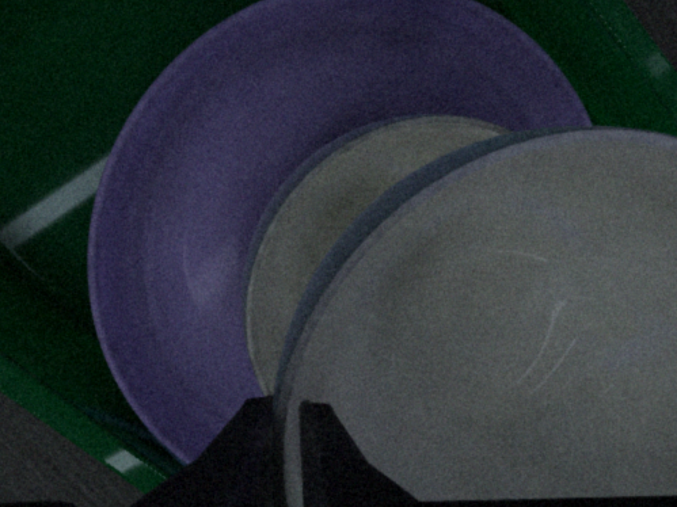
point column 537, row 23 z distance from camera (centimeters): 28.6
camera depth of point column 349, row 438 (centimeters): 11.6
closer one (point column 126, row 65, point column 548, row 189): point column 548, row 189
